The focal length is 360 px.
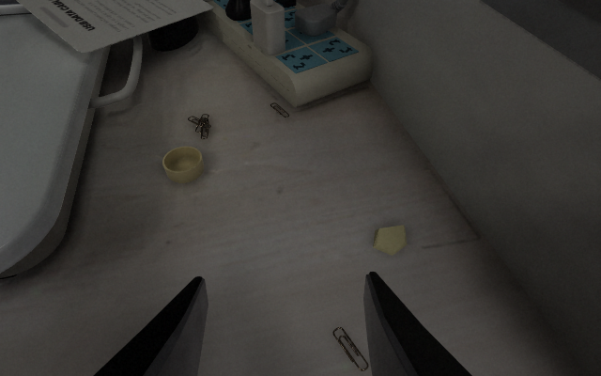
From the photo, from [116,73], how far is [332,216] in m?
0.295

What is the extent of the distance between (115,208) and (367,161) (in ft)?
0.656

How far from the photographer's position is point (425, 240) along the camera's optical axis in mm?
251

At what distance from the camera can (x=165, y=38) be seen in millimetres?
417

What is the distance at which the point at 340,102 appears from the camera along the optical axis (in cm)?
35.9

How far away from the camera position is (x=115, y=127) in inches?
13.04

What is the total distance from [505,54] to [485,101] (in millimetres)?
32

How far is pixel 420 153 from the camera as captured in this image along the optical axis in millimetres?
310

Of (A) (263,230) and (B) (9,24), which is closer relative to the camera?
(A) (263,230)

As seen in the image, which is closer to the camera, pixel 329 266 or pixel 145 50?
pixel 329 266

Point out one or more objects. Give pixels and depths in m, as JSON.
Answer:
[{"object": "pale yellow short cylinder", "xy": [179, 158], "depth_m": 0.300}, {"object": "pale yellow pentagonal block", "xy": [392, 242], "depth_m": 0.246}, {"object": "white charger plug", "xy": [270, 44], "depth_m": 0.349}, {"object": "grey plug", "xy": [308, 17], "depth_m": 0.375}]

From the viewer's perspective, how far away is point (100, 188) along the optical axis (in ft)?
0.922

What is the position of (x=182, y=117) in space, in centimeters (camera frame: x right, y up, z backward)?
(-11.2, 6.7, -34.2)

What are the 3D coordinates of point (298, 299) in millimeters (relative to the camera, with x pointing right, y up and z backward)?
(-1, -68, -221)

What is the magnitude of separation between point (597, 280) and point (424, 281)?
0.282 feet

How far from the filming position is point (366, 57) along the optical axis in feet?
1.200

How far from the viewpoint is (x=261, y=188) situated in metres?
0.282

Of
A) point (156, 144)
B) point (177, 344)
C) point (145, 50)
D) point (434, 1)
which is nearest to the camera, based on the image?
point (177, 344)
